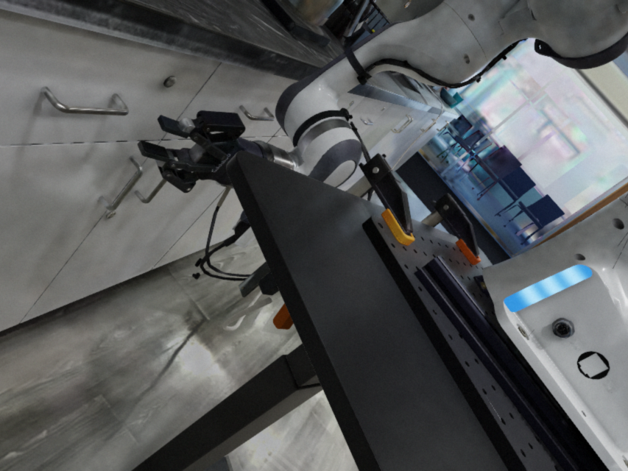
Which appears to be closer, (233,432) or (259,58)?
(233,432)

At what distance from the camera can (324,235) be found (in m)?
0.38

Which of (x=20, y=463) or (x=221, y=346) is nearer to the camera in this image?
(x=20, y=463)

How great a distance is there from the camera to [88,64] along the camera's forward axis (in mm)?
490

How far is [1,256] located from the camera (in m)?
0.69

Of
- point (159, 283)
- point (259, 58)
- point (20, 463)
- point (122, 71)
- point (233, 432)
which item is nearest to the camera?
point (122, 71)

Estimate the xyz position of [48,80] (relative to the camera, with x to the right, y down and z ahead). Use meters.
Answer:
(-0.272, -0.159, 0.471)

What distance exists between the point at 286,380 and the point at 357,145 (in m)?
0.37

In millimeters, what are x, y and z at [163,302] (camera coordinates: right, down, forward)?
(-451, 202, 1371)

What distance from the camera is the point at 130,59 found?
1.734ft

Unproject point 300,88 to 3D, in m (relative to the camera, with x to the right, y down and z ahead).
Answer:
(-0.023, -0.238, 0.739)

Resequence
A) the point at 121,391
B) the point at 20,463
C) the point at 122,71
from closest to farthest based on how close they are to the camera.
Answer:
the point at 122,71
the point at 20,463
the point at 121,391

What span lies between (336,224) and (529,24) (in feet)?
1.39

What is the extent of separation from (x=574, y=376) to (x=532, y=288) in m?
0.08

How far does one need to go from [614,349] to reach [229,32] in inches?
22.10

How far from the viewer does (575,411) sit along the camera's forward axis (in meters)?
0.37

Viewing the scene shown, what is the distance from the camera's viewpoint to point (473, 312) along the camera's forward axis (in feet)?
1.35

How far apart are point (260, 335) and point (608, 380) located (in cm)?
130.6

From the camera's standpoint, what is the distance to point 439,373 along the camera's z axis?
1.205 feet

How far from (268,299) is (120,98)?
0.30 meters

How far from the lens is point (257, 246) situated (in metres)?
1.94

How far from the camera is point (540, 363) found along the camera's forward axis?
0.38m

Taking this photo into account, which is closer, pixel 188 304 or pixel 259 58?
pixel 259 58
